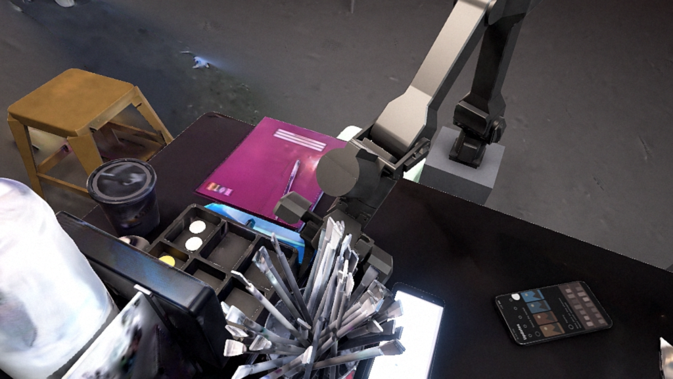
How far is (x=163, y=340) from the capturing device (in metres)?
0.393

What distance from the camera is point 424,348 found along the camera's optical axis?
0.504 meters

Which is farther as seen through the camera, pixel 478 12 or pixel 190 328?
pixel 478 12

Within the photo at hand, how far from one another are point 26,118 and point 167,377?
1.220m

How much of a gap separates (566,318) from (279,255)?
0.459 m

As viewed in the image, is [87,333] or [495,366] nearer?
[87,333]

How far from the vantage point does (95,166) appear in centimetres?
128.0

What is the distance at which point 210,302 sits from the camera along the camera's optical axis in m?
0.347

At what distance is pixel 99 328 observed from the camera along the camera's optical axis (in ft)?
1.054

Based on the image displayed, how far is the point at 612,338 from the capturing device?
55.5 centimetres

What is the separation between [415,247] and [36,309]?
1.674ft

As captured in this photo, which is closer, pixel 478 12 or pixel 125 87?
pixel 478 12

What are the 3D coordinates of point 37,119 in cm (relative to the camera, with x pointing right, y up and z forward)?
(-95.2, 22.3, 122.2)

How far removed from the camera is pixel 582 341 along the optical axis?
550 mm

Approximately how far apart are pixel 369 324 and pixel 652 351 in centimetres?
49.1

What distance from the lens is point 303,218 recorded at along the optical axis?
0.554 meters

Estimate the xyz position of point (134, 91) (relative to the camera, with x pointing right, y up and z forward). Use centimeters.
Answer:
(-72.6, 35.3, 137.6)
